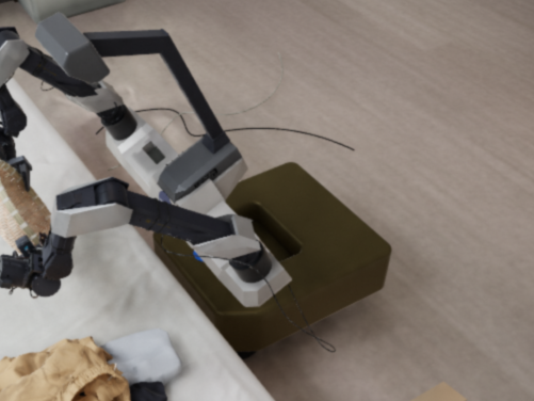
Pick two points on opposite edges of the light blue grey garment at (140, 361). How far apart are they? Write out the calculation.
True size: about 13.4 cm
Opposite edges: (118, 369), (175, 350)
Apparent size = sqrt((175 - 118)^2 + (369 - 350)^2) = 60 px
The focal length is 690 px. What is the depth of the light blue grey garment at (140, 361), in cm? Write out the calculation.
Distance = focal length * true size / apparent size = 690 * 13.4 / 60 = 154.1 cm
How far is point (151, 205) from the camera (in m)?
1.339
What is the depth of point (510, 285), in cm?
227.4
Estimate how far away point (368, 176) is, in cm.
268.9
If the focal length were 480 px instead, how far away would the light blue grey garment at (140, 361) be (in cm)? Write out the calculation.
Distance = focal length * true size / apparent size = 480 * 13.4 / 60 = 107.2 cm
